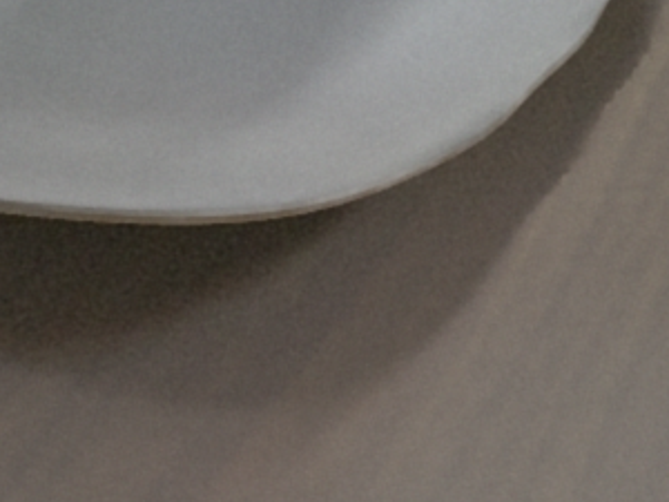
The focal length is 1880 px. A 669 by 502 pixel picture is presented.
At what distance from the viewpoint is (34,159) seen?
0.293m

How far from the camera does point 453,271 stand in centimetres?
30.7

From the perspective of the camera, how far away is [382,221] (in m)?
0.316

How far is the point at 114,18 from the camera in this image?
1.160 feet

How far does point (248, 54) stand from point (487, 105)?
57 millimetres

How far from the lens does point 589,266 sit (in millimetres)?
311

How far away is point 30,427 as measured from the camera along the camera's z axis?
0.265 meters

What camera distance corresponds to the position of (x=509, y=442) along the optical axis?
0.273 m

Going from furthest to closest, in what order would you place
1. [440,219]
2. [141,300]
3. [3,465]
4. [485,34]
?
[485,34] → [440,219] → [141,300] → [3,465]

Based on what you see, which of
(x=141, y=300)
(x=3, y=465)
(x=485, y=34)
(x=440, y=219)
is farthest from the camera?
(x=485, y=34)

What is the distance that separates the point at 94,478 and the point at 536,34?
0.126 meters

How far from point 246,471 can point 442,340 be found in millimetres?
44

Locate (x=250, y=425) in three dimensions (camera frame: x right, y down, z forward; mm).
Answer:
(-12, 25, 271)

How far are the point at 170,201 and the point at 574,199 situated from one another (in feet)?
0.289

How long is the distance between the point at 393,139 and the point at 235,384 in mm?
48

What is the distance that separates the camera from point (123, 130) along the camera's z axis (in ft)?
1.022

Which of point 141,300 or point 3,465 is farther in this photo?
point 141,300

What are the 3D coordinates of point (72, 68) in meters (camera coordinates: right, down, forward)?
(-0.047, -0.033, 0.336)

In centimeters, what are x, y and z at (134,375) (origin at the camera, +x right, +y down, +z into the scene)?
(-3.0, 1.9, 27.7)

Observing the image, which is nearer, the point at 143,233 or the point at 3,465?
the point at 3,465

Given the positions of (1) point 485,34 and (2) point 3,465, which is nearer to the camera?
(2) point 3,465

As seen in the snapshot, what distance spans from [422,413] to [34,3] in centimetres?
12.8

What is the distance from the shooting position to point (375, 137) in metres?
0.299
